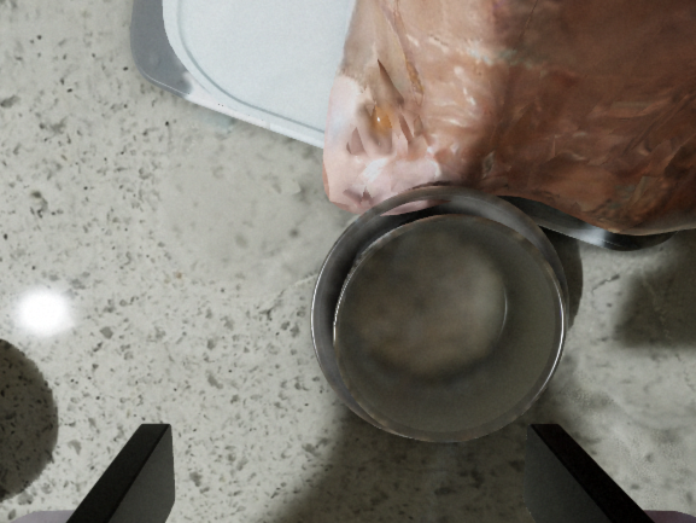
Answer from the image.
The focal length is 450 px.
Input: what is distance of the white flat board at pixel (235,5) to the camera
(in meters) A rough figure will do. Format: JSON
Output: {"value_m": 0.22}
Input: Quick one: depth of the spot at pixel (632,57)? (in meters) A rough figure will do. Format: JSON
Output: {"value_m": 0.15}
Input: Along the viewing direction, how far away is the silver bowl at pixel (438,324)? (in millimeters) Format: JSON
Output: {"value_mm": 259}
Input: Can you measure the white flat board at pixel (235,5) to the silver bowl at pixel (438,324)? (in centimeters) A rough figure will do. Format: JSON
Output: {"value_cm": 20}
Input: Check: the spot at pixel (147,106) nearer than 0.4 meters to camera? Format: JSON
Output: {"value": true}
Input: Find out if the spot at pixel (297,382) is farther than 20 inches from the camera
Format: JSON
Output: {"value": false}
